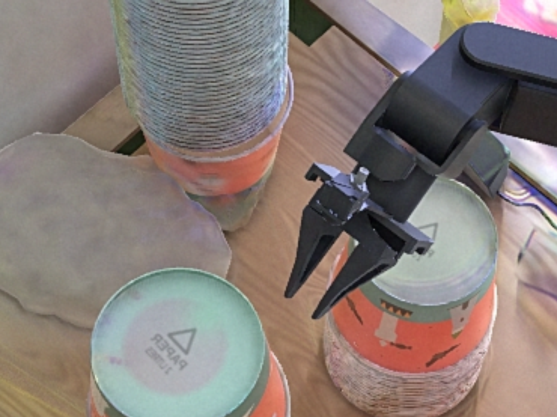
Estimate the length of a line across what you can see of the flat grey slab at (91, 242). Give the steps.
Real span ~ 18.3 cm
Endpoints: (71, 323), (114, 153)
Span in pixels = sqrt((114 - 71)**2 + (323 - 153)**2) = 175 px
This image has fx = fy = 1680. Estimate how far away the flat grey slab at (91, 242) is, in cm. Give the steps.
Distance = focal length * real span / span in pixels = 1680 * 18.3 / 175 = 175.7 cm
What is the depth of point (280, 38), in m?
1.548
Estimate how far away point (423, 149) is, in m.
1.271
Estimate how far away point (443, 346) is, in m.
1.538
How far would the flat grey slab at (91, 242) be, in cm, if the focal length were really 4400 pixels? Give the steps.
Distance = focal length * real span / span in pixels = 4400 * 18.3 / 175 = 460.1 cm
